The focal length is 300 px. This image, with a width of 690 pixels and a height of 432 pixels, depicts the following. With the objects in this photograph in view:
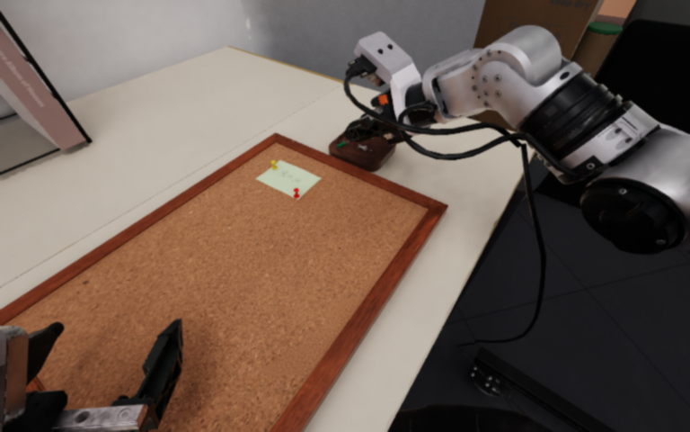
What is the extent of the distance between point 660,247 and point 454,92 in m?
0.194

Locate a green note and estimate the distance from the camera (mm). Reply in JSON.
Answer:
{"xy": [303, 179], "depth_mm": 418}

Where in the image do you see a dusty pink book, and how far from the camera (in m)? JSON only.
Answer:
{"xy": [14, 76], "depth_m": 0.406}

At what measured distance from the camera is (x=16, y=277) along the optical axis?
332mm

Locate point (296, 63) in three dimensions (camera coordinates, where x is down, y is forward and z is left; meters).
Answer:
(-0.475, 0.944, 0.153)

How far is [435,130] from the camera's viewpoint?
0.245 metres

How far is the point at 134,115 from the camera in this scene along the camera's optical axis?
0.571 m

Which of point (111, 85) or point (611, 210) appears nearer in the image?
point (611, 210)

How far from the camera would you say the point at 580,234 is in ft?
4.463

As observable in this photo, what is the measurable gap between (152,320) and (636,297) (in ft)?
5.128

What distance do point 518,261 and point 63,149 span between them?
1.439 m

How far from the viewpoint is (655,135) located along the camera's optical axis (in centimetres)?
21.8

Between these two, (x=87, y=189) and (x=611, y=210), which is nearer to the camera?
(x=611, y=210)

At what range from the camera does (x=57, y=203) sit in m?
0.410

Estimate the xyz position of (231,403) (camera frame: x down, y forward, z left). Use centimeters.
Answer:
(14.6, 23.6, 8.9)

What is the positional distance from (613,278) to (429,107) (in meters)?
1.390

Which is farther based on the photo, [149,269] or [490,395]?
[490,395]

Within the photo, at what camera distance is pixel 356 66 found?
0.317 metres

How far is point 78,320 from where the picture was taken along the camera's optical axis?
0.284m
